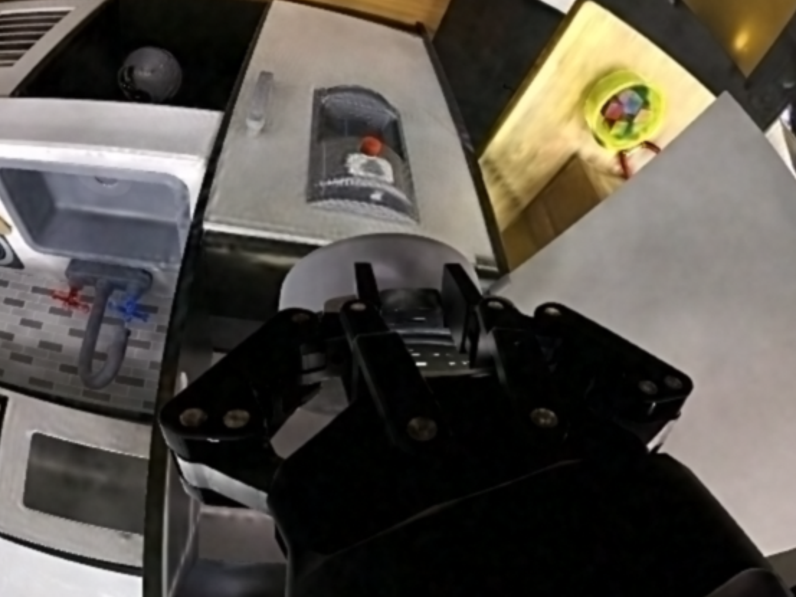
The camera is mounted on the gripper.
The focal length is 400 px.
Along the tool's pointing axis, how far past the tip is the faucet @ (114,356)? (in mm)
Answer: 170 mm more.
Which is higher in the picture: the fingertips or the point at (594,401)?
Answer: In the picture, the fingertips appear higher than the point at (594,401).
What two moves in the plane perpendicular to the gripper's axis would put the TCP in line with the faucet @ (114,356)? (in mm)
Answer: It's 276 mm to the left and 168 mm down.
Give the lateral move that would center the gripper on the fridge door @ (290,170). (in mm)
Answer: I'd say 73 mm to the left.
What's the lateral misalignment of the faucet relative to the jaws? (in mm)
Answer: Roughly 276 mm to the left for the faucet.
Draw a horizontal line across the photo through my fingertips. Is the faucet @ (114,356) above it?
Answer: No.
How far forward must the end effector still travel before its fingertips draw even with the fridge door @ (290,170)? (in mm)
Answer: Approximately 221 mm.
